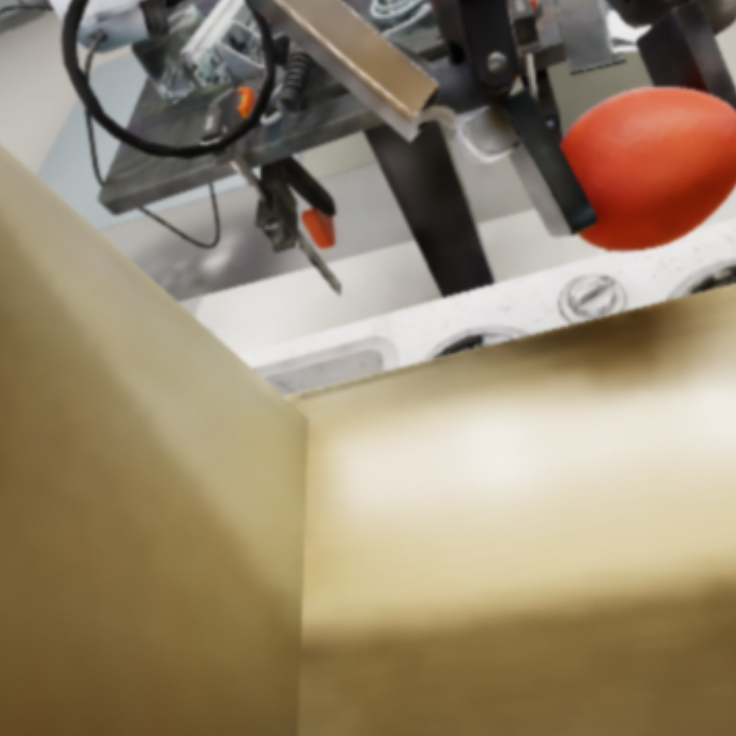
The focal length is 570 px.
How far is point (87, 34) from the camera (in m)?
0.532
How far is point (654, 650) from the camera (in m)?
0.129
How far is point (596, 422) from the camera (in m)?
0.162
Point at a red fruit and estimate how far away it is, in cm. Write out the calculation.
Pixel: (648, 180)
Edge pixels: (644, 87), (673, 241)
Apparent span = sqrt((673 - 644)^2 + (241 - 87)^2) = 157 px
Real span: about 3.7 cm
Depth = focal length * real span / apparent span = 570 * 3.7 / 157 = 13.4 cm
